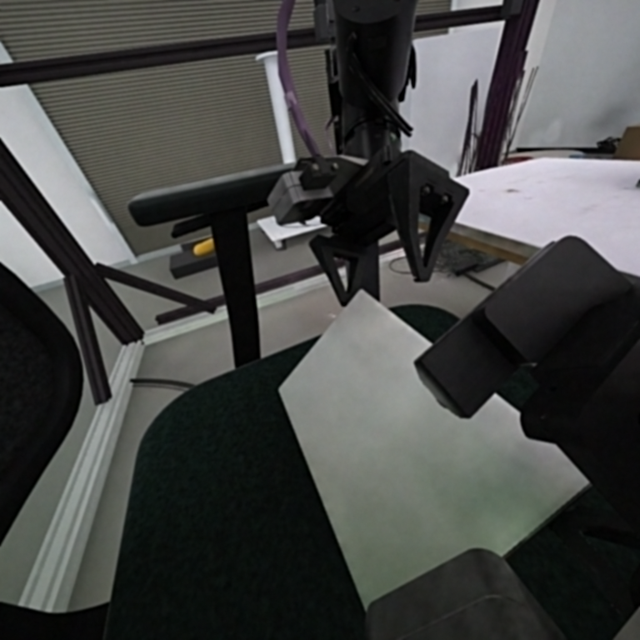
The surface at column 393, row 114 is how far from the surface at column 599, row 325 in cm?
23.7

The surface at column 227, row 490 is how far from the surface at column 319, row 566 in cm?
11.4

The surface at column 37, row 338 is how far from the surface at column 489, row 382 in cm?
39.9

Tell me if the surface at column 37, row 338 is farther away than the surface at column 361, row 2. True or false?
true

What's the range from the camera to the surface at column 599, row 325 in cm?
6.4

